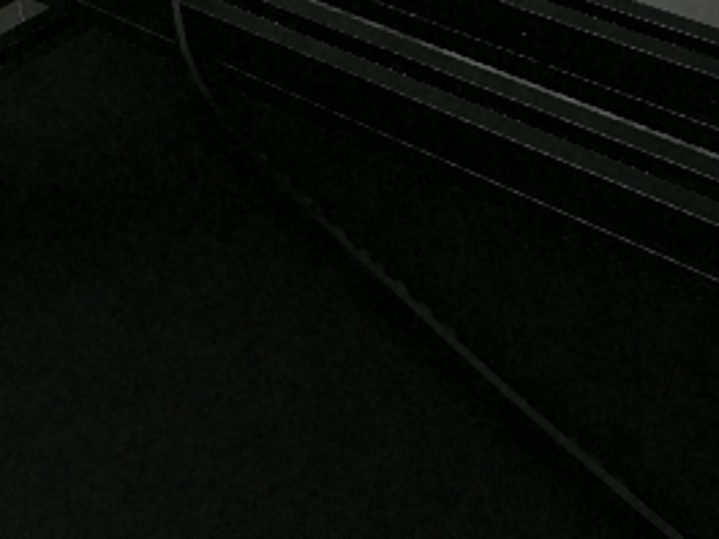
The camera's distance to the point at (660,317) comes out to 0.340 m.
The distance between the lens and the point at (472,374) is 0.316 m.
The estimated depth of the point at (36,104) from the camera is 0.421 m.
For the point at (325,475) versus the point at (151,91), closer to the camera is the point at (325,475).
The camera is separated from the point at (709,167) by 0.353 m.
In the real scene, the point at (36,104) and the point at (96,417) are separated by 0.157 m, point to point.
